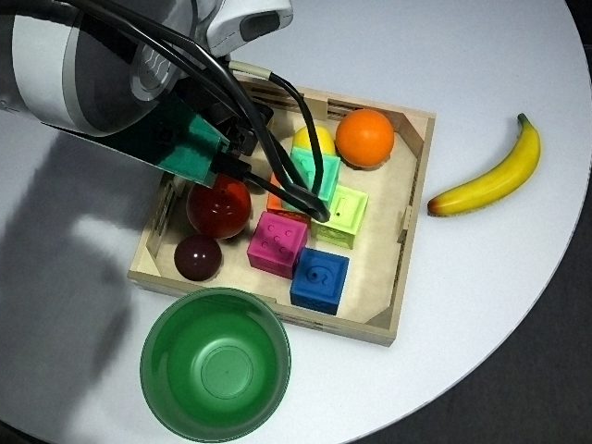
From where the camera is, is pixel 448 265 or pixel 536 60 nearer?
pixel 448 265

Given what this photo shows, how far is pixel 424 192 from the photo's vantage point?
0.75m

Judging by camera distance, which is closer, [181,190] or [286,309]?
[286,309]

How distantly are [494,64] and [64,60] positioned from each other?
669mm

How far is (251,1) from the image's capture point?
0.42 meters

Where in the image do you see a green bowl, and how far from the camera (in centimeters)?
[201,352], 67.9 centimeters

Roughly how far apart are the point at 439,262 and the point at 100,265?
407 mm

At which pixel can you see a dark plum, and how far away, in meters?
(193, 260), 0.668 meters

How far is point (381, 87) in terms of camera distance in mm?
805

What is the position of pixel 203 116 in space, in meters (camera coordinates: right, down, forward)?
(-0.078, -0.090, 0.513)

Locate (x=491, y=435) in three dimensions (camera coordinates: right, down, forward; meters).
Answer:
(0.434, 0.473, 1.334)

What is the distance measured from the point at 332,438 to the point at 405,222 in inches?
9.84

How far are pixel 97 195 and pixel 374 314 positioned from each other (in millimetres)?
373

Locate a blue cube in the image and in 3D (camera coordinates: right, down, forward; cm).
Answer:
(320, 286), at (2.7, 7.0, 65.3)

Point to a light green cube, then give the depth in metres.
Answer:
[352,200], 0.689 metres

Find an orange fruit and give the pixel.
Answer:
(360, 141)

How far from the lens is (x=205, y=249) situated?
2.208 feet

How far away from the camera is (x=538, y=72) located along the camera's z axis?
808 millimetres

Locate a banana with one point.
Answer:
(525, 147)

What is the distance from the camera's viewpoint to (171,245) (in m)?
0.73

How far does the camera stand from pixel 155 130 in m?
0.41

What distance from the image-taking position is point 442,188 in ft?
2.46
